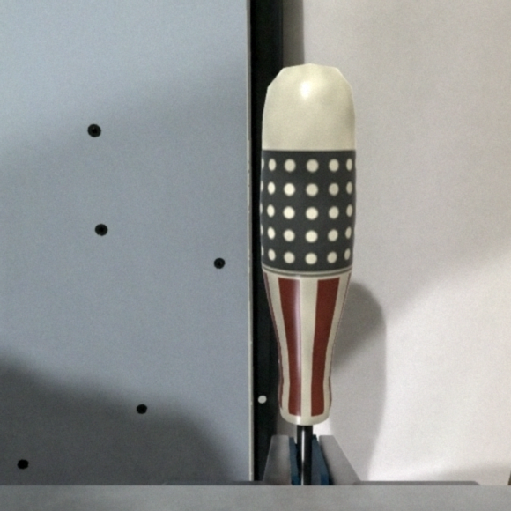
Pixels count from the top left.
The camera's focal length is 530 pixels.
Q: need to line up on the light grey sheet at 250,265, how much each way
A: Left: 2.2 cm, up: 7.6 cm.
Q: depth of the light grey sheet at 250,265
A: About 23.3 cm.
